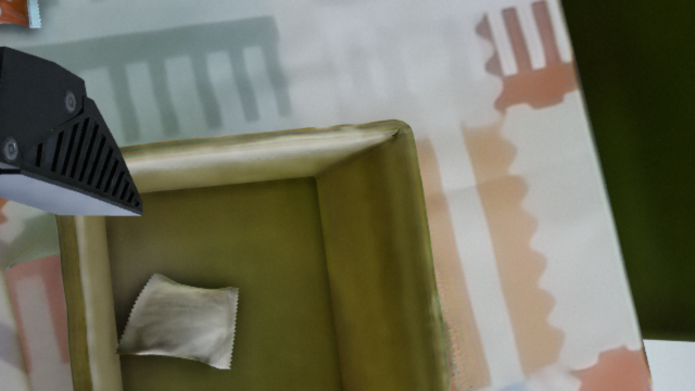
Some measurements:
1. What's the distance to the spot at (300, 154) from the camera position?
29.7 cm.
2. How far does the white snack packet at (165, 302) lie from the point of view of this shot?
35.2 cm.
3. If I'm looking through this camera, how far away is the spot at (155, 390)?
36.6 cm.
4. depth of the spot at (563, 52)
47.2 cm.
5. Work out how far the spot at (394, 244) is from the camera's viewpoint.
28.3 cm.
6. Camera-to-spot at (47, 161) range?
14.6 cm.
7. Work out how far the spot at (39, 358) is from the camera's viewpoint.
35.5 cm.
